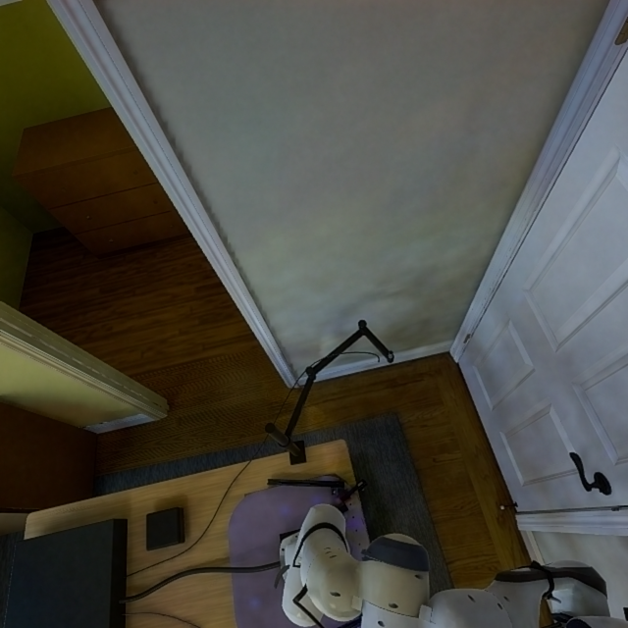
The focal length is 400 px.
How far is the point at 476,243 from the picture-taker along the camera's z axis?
143.9 centimetres

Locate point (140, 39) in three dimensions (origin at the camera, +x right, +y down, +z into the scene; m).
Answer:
(-0.300, -0.476, 0.688)

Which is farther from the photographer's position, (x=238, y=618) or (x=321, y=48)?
(x=238, y=618)

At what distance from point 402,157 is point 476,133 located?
0.625ft

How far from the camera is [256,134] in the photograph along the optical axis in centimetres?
88.9

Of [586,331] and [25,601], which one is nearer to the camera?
[586,331]

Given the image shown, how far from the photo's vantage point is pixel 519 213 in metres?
1.280

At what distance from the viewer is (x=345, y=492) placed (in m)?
1.363

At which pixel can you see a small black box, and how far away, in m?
(161, 536), 1.337 m

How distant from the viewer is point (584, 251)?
3.401 feet

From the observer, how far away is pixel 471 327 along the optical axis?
1957 millimetres

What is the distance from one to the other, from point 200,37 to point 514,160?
2.850 ft

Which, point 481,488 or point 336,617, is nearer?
point 336,617

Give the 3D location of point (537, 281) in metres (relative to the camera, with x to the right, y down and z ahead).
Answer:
(0.734, -0.108, 1.305)

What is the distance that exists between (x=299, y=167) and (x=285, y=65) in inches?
9.82

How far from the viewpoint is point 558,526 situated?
4.930ft

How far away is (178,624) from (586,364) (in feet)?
4.861

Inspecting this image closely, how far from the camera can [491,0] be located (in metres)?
0.741
